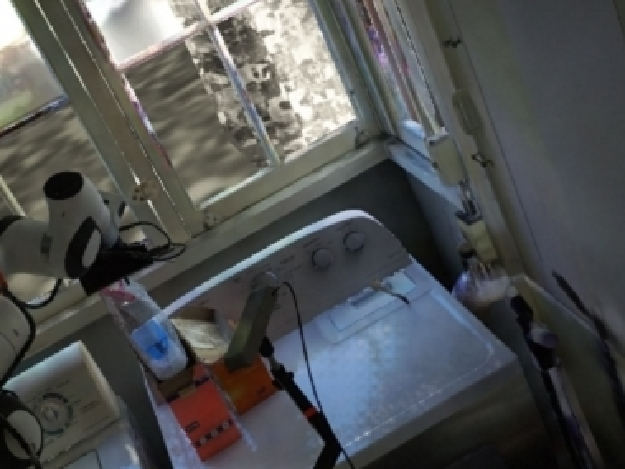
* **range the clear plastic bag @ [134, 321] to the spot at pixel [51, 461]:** 0.57 m
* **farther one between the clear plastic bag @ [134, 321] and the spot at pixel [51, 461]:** The spot at pixel [51, 461]
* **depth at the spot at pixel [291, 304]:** 2.37 m
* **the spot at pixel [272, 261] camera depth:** 2.38 m
